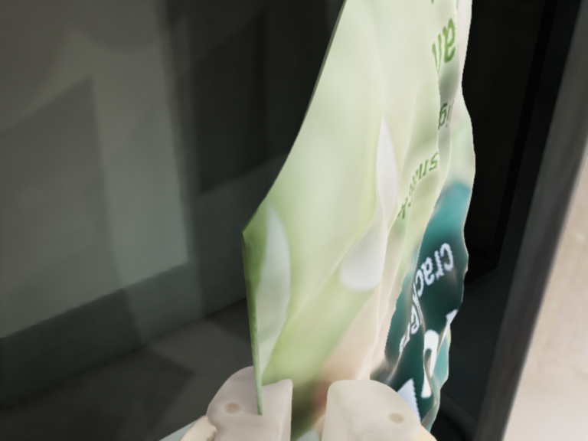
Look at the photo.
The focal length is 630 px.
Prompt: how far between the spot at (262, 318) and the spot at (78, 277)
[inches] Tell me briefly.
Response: Looks like 14.6 inches.

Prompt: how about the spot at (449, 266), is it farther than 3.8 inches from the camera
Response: Yes

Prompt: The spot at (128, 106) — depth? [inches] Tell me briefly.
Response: Roughly 15.3 inches.

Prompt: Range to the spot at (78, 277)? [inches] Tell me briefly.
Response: 16.7 inches from the camera.

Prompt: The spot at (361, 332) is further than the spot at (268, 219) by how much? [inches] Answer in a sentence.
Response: My estimate is 2.1 inches.

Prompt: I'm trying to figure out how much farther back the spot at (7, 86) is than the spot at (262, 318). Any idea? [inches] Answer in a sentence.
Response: I'd say 10.1 inches.

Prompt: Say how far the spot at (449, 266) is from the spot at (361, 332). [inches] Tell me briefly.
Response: roughly 3.6 inches

